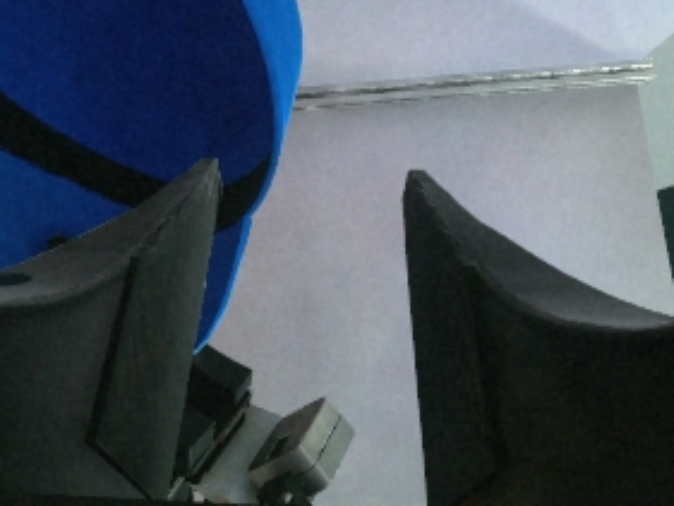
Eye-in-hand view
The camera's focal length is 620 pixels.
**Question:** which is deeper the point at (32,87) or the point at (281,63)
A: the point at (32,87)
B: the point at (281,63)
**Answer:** A

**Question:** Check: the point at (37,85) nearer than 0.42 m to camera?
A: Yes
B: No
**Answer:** A

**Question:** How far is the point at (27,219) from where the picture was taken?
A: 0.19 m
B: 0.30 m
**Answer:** B

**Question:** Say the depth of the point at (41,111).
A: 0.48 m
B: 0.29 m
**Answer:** B

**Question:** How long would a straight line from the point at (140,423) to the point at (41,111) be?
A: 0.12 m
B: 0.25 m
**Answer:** B

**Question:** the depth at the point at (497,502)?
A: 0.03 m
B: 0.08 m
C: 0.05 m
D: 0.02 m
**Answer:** B

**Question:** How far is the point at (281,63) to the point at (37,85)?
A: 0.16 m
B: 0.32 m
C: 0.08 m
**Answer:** A

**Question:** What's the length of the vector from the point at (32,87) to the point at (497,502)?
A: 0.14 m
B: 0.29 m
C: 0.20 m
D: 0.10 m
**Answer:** B

